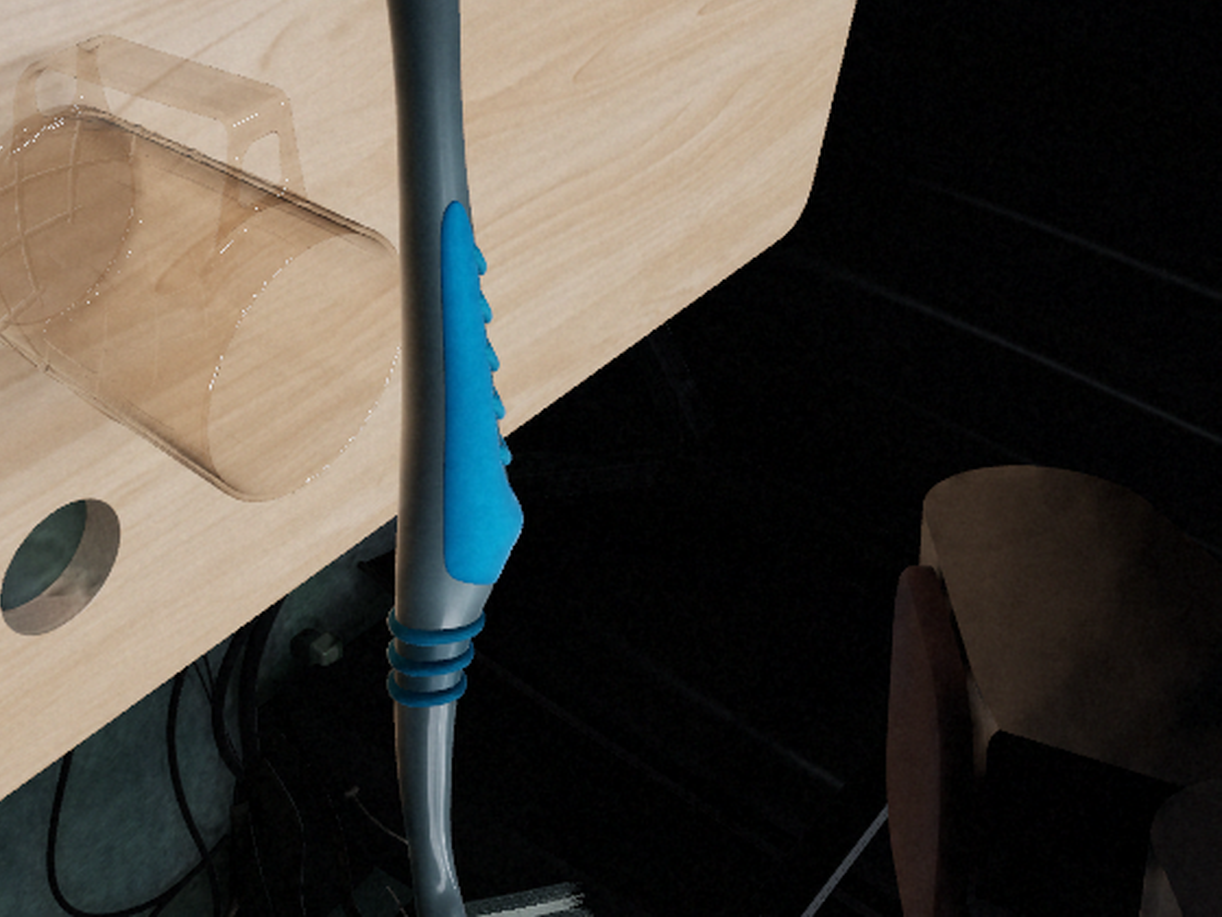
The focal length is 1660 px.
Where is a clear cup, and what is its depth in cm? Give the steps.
Location: (90, 282)
Opposite edges: (6, 131), (388, 379)
Size in the image = √((388 − 6)² + (379 − 131)²) = 455 px
Actual size ≈ 11.9 cm
Distance = focal length × actual size / size in the image = 1660 × 11.9 / 455 = 43.4 cm
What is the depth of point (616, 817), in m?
1.824
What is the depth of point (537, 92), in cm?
65.7
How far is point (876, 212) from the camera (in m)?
1.894
